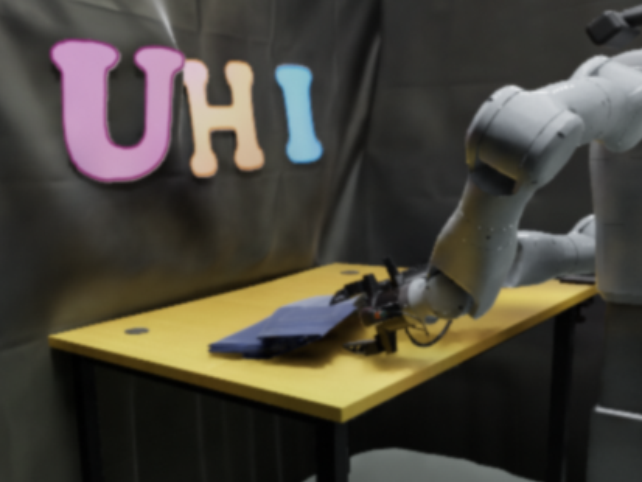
Which is nearer to the camera, would you say: the blue jeans at (x=294, y=333) or the surface at (x=288, y=187)? Reply in plain English. Should be the blue jeans at (x=294, y=333).
From this vantage point, how far off is the surface at (x=181, y=437) (metres)? A rough figure will do. Reply in plain English. Its depth is about 1.9 m.
How far is the surface at (x=181, y=437) located from the surface at (x=288, y=187) (metres)? A rough figure will do. Reply in plain English. Roughly 0.8 m.
how much deeper in the frame is the surface at (x=282, y=226) than the surface at (x=86, y=187)
Give it in metres. A rough figure will do. Reply in plain English. Roughly 0.6 m.
Find the real distance, not the image one, between the blue jeans at (x=294, y=333) and the surface at (x=627, y=305). Give it in metres. A rough figure will do. Reply in plain English. ~0.6 m
Give me the depth of the surface at (x=356, y=143). Give it in metres. A rough figure will do. Reply in plain English. About 2.7 m from the camera.
Depth of the surface at (x=233, y=173) minus depth of the surface at (x=627, y=305) (metres)? A rough figure will do. Reply in plain English. 0.6 m farther.
need distance the surface at (x=233, y=173) to the surface at (x=86, y=187)
Give it in metres. A rough figure will do. Reply in plain English. 0.5 m
